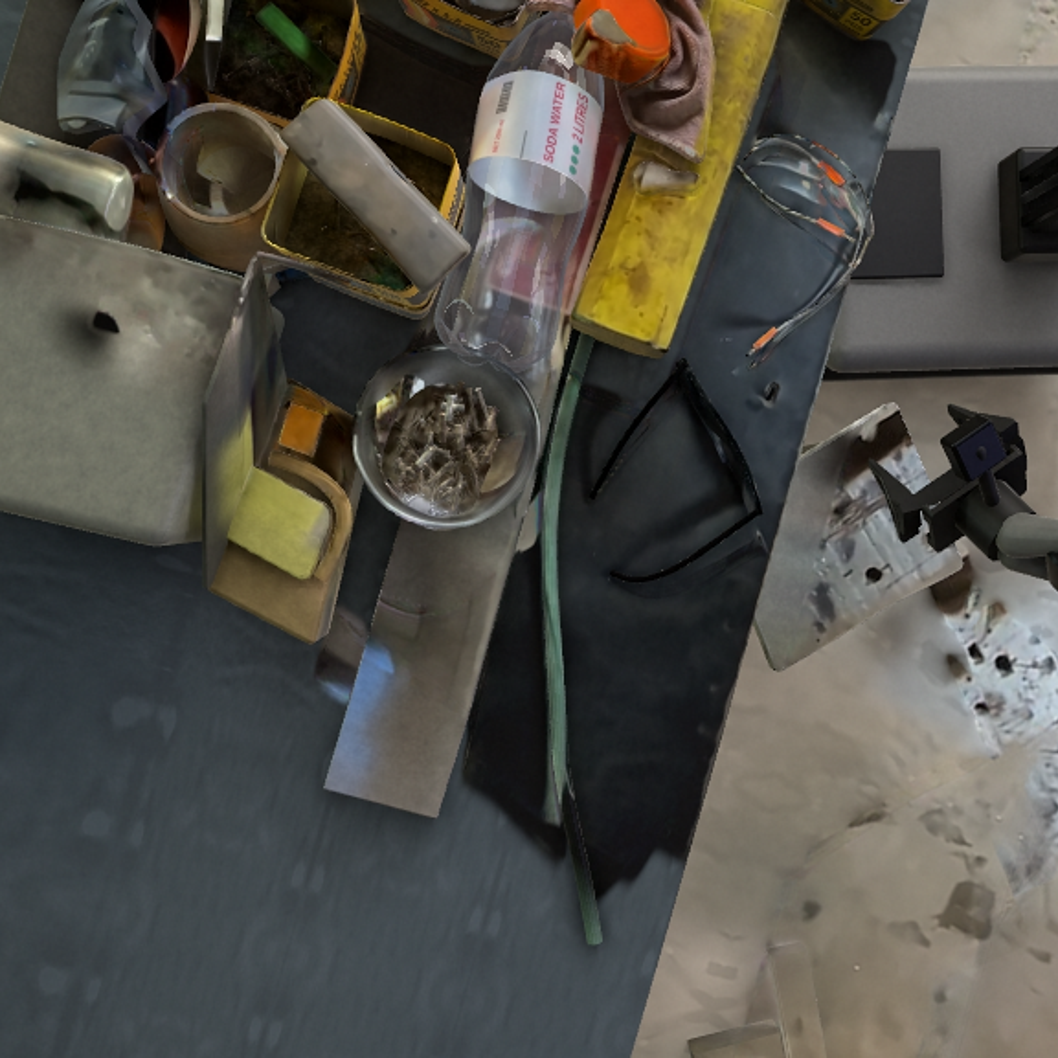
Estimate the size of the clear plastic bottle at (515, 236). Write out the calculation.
Actual size ≈ 32.1 cm
Opposite edges: (490, 361), (562, 13)
Size in pixels = sqrt((562 - 490)^2 + (361 - 13)^2) = 355 px
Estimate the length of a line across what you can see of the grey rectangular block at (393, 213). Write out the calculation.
Actual size ≈ 17.0 cm
Opposite edges: (301, 112), (449, 273)
Size in pixels = sqrt((449 - 301)^2 + (273 - 112)^2) = 219 px
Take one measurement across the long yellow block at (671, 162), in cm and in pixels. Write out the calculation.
Actual size ≈ 9.3 cm
Opposite edges: (632, 148), (728, 183)
Size in pixels = sqrt((728 - 632)^2 + (183 - 148)^2) = 102 px
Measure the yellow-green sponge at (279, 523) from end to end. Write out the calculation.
Actual size ≈ 8.2 cm
Opposite edges: (239, 501), (323, 547)
Size in pixels = sqrt((323 - 239)^2 + (547 - 501)^2) = 96 px
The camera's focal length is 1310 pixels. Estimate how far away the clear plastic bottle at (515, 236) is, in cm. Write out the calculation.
Distance = focal length * actual size / size in pixels = 1310 * 32.1 / 355 = 118.5 cm
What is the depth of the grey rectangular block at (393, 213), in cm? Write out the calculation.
Distance = focal length * actual size / size in pixels = 1310 * 17.0 / 219 = 101.7 cm
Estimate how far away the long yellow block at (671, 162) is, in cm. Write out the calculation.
Distance = focal length * actual size / size in pixels = 1310 * 9.3 / 102 = 119.4 cm
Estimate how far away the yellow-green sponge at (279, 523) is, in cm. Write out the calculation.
Distance = focal length * actual size / size in pixels = 1310 * 8.2 / 96 = 111.9 cm
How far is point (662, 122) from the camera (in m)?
1.17
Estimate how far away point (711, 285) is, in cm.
127.9
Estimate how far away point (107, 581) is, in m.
1.24
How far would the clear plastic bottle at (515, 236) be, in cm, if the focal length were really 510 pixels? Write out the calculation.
Distance = focal length * actual size / size in pixels = 510 * 32.1 / 355 = 46.1 cm
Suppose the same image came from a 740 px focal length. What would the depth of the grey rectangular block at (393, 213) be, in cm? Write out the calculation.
Distance = focal length * actual size / size in pixels = 740 * 17.0 / 219 = 57.4 cm
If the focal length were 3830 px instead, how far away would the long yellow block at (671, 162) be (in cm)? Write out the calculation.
Distance = focal length * actual size / size in pixels = 3830 * 9.3 / 102 = 349.2 cm
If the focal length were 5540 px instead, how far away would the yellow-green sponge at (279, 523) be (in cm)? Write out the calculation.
Distance = focal length * actual size / size in pixels = 5540 * 8.2 / 96 = 473.2 cm
